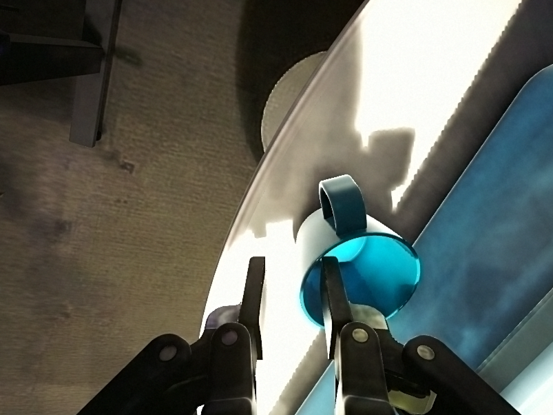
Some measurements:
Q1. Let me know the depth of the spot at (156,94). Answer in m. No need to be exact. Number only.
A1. 1.07

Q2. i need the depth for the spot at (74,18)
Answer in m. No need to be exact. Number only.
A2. 0.94

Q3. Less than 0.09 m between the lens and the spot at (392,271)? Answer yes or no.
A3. no

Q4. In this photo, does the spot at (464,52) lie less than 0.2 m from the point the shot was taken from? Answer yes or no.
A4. yes

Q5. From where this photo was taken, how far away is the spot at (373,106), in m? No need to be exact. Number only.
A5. 0.14

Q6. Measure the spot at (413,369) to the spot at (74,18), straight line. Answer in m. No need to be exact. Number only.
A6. 1.26

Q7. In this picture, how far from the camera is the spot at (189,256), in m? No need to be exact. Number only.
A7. 1.41

